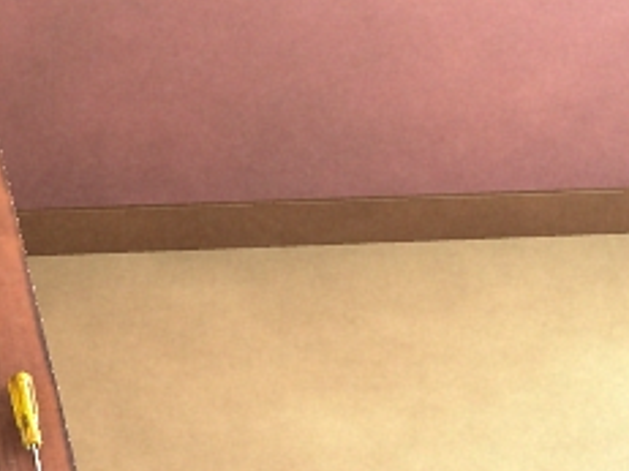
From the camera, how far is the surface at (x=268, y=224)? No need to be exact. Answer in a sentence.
The depth of the surface at (x=268, y=224) is 4.6 metres.
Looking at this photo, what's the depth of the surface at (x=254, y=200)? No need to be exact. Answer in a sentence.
Along the camera's viewing axis, the surface at (x=254, y=200) is 4.6 metres out.
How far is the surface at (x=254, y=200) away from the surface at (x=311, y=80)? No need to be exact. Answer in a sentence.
Measured in 3D, the distance from the surface at (x=254, y=200) to the surface at (x=311, y=80) is 0.2 metres.
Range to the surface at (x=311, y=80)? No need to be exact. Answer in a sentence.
The z-distance from the camera to the surface at (x=311, y=80) is 4.5 metres.
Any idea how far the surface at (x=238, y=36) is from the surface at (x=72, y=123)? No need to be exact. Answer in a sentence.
The 3D distance between the surface at (x=238, y=36) and the surface at (x=72, y=123) comes to 0.3 metres.
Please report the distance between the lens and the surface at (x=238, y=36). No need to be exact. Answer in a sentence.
The surface at (x=238, y=36) has a depth from the camera of 4.4 metres.
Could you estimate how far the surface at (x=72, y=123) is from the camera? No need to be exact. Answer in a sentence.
Seen from the camera, the surface at (x=72, y=123) lies at a depth of 4.5 metres.
